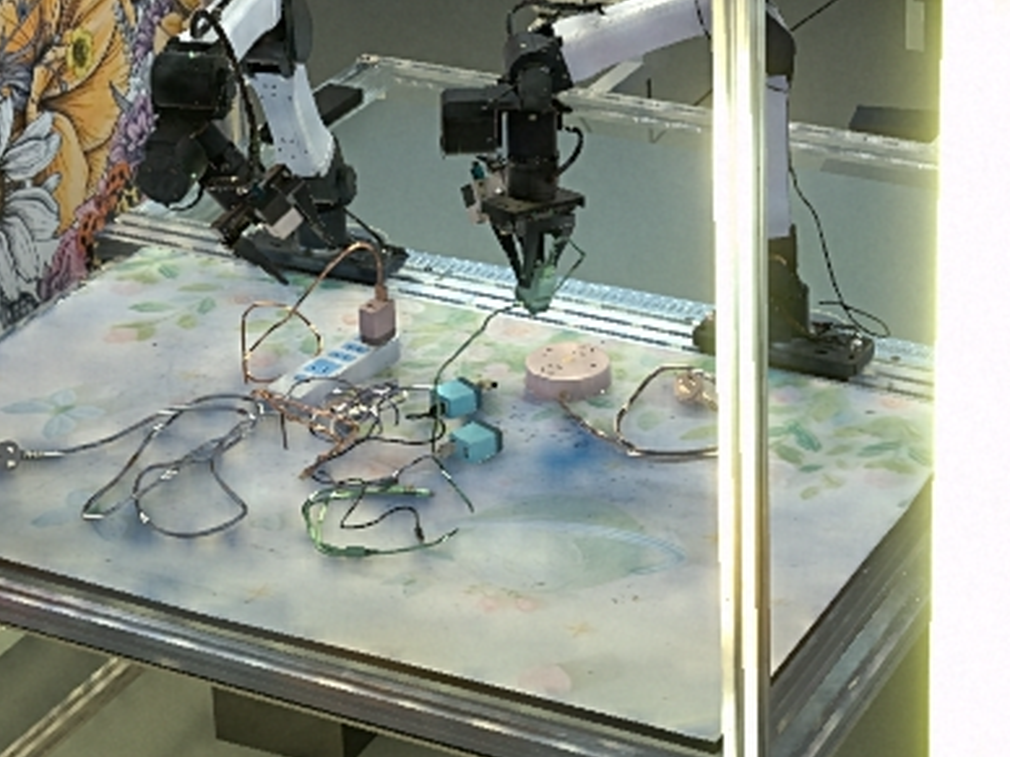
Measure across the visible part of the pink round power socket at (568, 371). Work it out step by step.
Real span: about 9.4 cm
Edges: (526, 371), (611, 371)
Apparent span = 611 - 526 = 85 px
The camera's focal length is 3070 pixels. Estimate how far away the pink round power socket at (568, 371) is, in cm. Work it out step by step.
Depth = focal length * real span / apparent span = 3070 * 9.4 / 85 = 339.5 cm
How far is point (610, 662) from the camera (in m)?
2.910
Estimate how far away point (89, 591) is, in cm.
308.5
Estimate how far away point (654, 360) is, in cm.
349.2
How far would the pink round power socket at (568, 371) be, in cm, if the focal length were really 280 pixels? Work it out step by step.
Depth = focal length * real span / apparent span = 280 * 9.4 / 85 = 31.0 cm
